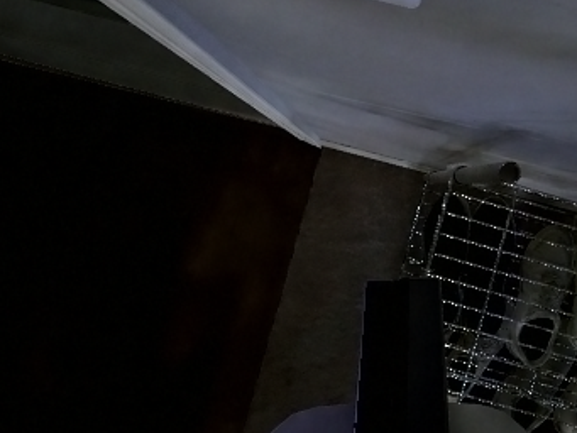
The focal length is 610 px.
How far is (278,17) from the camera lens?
345 millimetres

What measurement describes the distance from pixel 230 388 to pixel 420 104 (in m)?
1.134

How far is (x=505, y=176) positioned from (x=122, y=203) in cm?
110.5

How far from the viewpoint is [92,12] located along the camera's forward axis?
5.086 feet

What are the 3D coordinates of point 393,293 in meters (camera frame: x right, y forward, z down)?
(0.018, 0.101, 0.013)

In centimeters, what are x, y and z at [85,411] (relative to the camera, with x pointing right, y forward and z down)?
(-44.4, 155.3, 44.1)

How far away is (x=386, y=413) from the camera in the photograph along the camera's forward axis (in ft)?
0.270

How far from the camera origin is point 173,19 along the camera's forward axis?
1.278ft

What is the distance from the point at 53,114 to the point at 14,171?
159 mm

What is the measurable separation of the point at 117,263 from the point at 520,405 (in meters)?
0.992

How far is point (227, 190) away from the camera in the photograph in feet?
4.868

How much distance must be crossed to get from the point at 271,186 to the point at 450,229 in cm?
46.5

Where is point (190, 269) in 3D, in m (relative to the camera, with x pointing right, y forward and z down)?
(-0.214, 1.505, 0.119)

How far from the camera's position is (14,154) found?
155.1cm

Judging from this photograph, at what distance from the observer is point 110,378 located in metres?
1.542

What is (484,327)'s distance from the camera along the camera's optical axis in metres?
1.221

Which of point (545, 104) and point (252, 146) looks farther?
point (252, 146)

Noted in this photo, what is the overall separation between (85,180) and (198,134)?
28.0 centimetres

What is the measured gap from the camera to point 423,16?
0.858 ft
